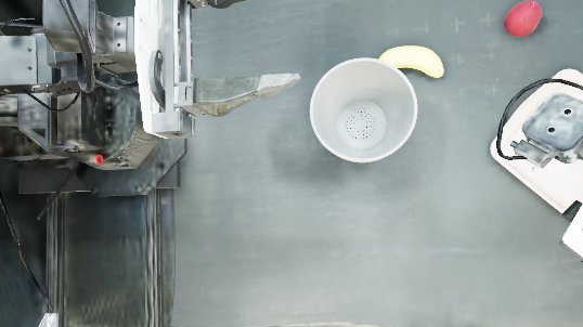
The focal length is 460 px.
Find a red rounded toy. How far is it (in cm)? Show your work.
Position in the image: (515, 21)
Endpoints: (509, 32), (538, 3)
Size in the image = √((538 - 509)² + (32 - 3)²) = 41 px
True size ≈ 5.1 cm
Depth = focal length · true size / size in the image = 460 · 5.1 / 41 = 57.2 cm
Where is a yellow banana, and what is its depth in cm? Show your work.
Position in the image: (416, 61)
Endpoints: (385, 51), (441, 65)
Size in the image = √((441 - 385)² + (65 - 51)²) = 58 px
True size ≈ 7.5 cm
Depth = focal length · true size / size in the image = 460 · 7.5 / 58 = 59.5 cm
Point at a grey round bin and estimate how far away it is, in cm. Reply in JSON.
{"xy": [385, 107], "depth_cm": 62.9}
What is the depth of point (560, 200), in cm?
58.1
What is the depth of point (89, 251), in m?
0.725
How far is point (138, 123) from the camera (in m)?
0.615
